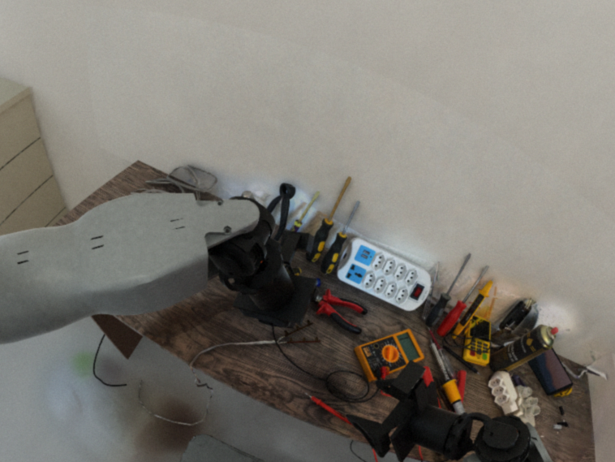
From the lens, the yellow multimeter at (x=378, y=356) is about 54.2 centimetres away.
The distance of the red pliers at (x=348, y=325) from the white power strip at (x=363, y=269) is about 12.3 centimetres.
In camera coordinates, the white plug adapter at (x=504, y=386) has a depth of 52.3 centimetres.
The distance between the camera and the red pliers at (x=348, y=325) comes out to 57.4 centimetres.
The camera sees the red screwdriver at (x=440, y=331) at a depth of 61.1 centimetres.
Comparing how far pixel (x=174, y=203) and the spray can at (x=507, y=360) are from the camera, the nearer is pixel (x=174, y=203).
The white power strip at (x=363, y=269) lies at roughly 63.5 centimetres from the camera.
Between pixel (x=593, y=178) and the smartphone at (x=552, y=373), the greater distance from the camera belongs to the smartphone at (x=552, y=373).
